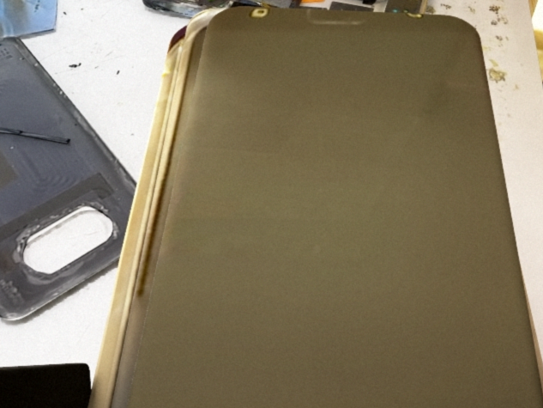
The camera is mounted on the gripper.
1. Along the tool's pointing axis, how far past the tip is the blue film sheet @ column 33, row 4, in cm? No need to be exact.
27 cm along the approach axis.
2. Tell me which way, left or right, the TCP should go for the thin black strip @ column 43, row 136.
Left, as far as I can tell.
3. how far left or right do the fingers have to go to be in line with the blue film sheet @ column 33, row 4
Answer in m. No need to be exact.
I'd say 0.17 m to the left.
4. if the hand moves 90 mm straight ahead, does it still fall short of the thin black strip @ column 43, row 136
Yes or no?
Yes
